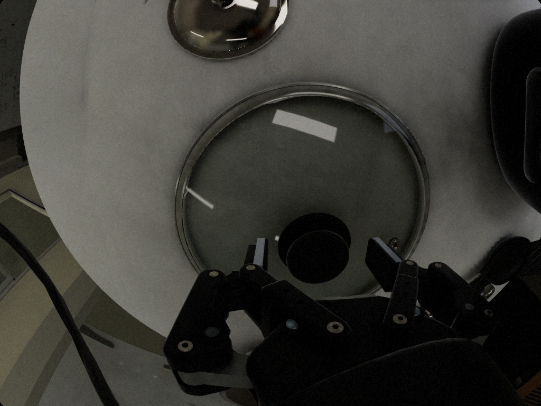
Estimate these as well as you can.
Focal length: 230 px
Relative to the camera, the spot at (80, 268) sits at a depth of 0.517 metres.
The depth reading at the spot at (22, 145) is 0.815 metres.
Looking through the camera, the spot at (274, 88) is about 0.152 metres away.
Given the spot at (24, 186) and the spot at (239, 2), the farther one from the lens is the spot at (24, 186).
